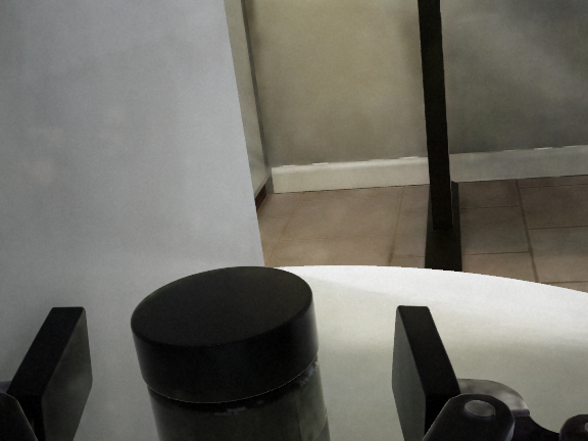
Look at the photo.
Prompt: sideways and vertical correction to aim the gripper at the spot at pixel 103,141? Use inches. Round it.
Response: left 2, up 1

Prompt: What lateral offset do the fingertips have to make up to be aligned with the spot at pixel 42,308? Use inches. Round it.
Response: left 2

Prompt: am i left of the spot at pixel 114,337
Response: no

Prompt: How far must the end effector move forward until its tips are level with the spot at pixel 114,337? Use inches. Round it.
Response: 3

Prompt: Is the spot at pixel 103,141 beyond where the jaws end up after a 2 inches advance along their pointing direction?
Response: yes

